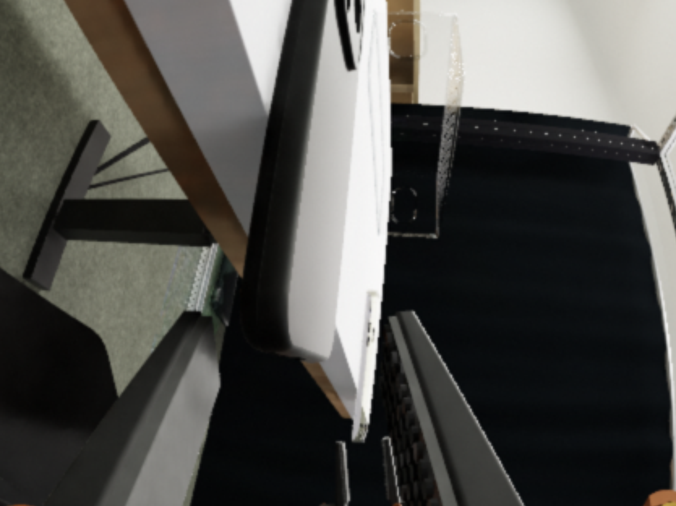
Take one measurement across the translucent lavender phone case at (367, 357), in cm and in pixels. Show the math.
Physical size ≈ 14.4 cm
Edge pixels: (359, 442), (374, 290)
Size in the image = √((374 − 359)² + (442 − 290)²) = 153 px
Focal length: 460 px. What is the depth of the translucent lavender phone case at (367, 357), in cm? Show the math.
Depth = focal length × physical size / size in the image = 460 × 14.4 / 153 = 43.3 cm
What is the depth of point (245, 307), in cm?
9.6
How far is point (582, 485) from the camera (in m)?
1.35
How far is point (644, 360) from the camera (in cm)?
147.8
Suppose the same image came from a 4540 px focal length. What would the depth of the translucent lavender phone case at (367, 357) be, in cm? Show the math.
Depth = focal length × physical size / size in the image = 4540 × 14.4 / 153 = 427.3 cm
